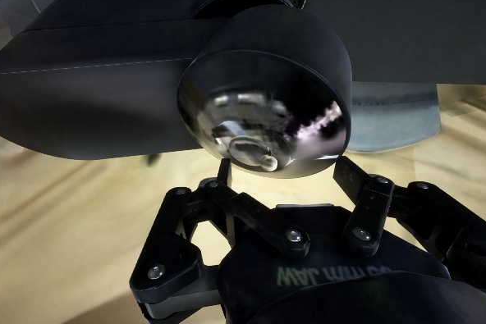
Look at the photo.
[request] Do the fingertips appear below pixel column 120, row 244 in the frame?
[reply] no
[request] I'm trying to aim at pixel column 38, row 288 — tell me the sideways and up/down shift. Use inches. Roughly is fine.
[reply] 13 inches to the left / 9 inches down
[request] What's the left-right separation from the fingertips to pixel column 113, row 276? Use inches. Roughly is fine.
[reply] 10 inches to the left
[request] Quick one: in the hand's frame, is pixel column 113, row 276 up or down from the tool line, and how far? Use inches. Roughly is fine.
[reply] 10 inches down
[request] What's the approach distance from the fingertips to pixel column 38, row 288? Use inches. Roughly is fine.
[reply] about 1 inch
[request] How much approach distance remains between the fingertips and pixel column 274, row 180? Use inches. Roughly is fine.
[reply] about 9 inches
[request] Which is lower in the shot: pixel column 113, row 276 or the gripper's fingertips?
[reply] pixel column 113, row 276
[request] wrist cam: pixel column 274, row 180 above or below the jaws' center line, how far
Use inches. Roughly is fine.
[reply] 7 inches down
